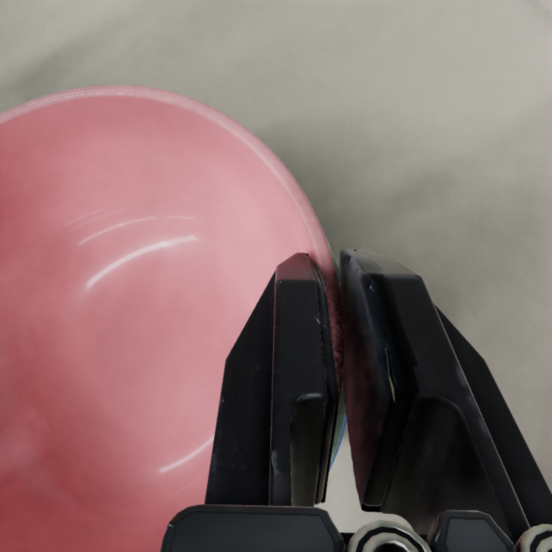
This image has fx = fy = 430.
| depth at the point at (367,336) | 6.5 centimetres |
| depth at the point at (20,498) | 12.8 centimetres |
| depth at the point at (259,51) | 23.1 centimetres |
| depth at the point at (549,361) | 16.1 centimetres |
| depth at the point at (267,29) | 23.4 centimetres |
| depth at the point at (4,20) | 28.1 centimetres |
